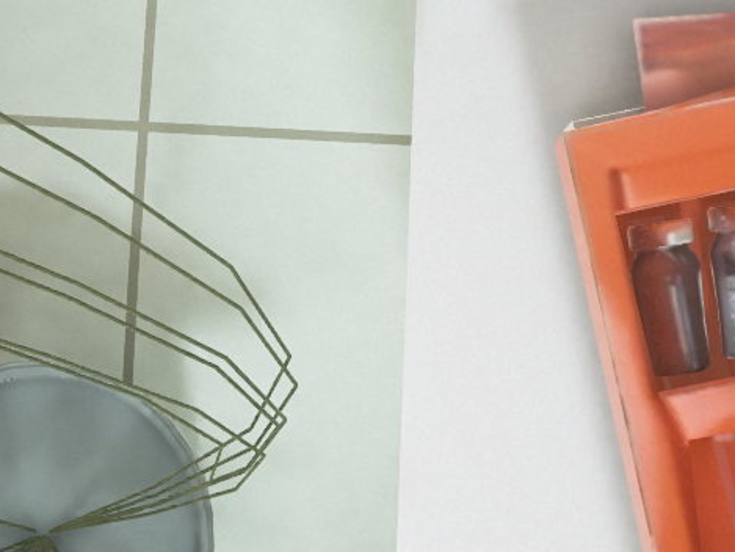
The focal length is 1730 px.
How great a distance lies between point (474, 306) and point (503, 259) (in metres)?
0.020

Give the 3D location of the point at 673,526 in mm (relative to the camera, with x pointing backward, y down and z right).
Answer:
(-544, 79, 96)

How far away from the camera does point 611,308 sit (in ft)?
1.798

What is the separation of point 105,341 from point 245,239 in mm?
147

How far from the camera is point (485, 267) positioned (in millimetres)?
617

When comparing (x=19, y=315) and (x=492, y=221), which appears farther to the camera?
(x=19, y=315)

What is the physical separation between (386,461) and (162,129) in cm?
34.2

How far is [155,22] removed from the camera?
1.488 metres

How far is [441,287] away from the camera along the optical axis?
2.025 ft

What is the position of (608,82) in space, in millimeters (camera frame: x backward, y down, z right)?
(-619, -69, 86)

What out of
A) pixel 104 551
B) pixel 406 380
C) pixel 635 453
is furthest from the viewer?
pixel 104 551

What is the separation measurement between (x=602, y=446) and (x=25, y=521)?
715mm

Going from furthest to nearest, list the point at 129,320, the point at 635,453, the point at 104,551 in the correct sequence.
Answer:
1. the point at 129,320
2. the point at 104,551
3. the point at 635,453

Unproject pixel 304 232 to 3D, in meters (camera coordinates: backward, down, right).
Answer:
(-1.480, -0.037, -0.054)

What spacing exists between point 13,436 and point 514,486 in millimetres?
699

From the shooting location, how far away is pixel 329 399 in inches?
58.08

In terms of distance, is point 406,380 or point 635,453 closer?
point 635,453

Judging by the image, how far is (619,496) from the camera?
61.4 cm

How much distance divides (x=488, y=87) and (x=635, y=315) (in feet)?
0.376

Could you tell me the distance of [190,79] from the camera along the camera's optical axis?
148.6 centimetres

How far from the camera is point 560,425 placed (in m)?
0.615

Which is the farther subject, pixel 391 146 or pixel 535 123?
pixel 391 146

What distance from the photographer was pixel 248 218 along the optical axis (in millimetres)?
1482
